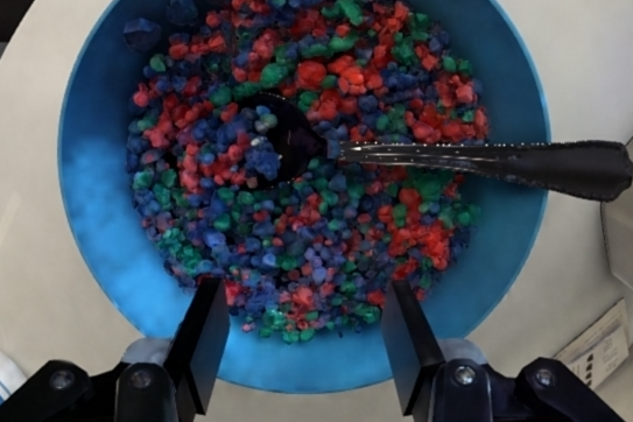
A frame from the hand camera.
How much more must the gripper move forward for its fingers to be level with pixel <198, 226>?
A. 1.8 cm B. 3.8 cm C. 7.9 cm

B. 3.8 cm

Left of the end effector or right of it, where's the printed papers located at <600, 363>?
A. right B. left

A. right

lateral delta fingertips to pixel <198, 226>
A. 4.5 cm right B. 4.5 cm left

B. 4.5 cm left

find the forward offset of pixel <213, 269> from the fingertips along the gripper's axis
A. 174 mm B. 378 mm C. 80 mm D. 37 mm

D. 37 mm

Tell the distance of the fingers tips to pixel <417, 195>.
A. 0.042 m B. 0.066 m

B. 0.066 m

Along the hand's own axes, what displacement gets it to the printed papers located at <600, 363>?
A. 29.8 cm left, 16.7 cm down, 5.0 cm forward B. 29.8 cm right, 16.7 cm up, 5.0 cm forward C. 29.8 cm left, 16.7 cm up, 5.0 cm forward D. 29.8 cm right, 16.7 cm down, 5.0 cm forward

D. 29.8 cm right, 16.7 cm down, 5.0 cm forward

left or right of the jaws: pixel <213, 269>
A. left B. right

A. left

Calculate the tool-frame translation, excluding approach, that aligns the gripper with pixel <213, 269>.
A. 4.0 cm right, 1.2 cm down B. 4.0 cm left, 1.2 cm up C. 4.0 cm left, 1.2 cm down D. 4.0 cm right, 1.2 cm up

C. 4.0 cm left, 1.2 cm down

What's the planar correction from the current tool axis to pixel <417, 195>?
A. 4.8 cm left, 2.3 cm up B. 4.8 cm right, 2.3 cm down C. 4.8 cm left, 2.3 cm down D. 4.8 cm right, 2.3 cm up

D. 4.8 cm right, 2.3 cm up

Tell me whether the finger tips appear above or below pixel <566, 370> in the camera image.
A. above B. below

A. above

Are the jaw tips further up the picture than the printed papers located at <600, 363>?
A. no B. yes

B. yes

